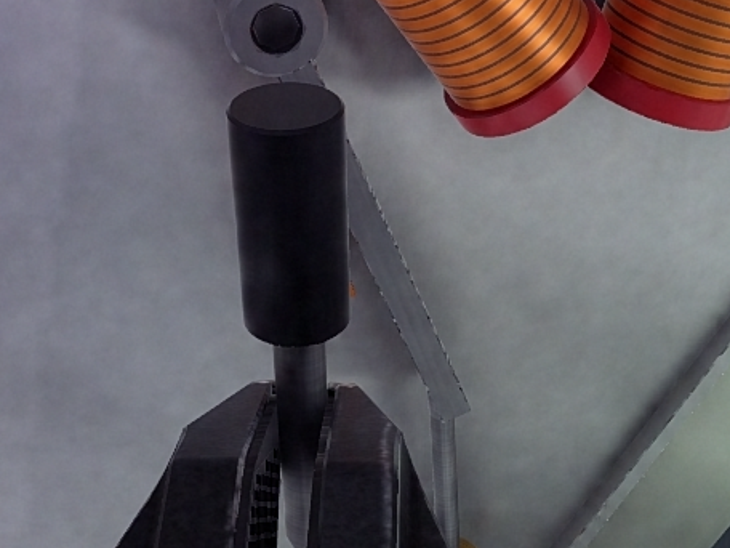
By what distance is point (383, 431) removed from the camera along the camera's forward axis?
13.7 cm

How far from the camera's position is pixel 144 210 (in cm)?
22.8

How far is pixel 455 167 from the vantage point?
23.6 centimetres

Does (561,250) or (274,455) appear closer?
(274,455)

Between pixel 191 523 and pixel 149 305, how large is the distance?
0.401 ft

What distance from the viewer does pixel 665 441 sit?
0.909 ft

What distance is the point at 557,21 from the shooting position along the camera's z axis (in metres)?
0.197

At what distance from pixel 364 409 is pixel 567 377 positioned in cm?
13.1

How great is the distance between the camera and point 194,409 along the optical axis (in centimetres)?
25.3

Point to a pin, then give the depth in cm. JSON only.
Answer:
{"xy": [271, 229], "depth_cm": 13.1}

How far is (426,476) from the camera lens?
0.275 metres

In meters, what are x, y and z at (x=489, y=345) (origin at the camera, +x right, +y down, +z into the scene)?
(0.025, 0.014, 0.260)

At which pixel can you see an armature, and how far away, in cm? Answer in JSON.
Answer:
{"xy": [367, 220], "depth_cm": 21.8}

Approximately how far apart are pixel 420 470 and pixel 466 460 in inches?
0.40

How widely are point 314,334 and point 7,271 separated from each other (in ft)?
0.352

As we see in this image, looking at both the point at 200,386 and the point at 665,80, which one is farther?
the point at 200,386

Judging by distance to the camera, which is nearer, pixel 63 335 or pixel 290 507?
pixel 290 507

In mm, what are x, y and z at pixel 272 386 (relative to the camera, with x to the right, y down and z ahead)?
(-11, 14, 155)

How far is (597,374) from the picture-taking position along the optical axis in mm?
270
